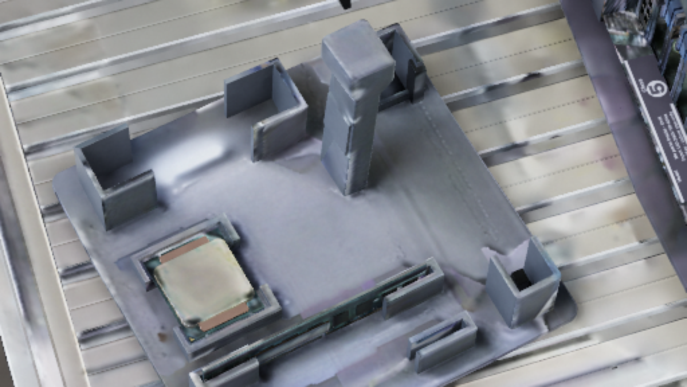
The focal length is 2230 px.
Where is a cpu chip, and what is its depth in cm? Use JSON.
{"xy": [187, 269], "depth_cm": 119.5}
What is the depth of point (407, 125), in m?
1.25
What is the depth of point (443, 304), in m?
1.20
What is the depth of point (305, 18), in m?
1.30
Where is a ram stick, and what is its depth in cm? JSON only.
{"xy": [260, 348], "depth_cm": 116.2}
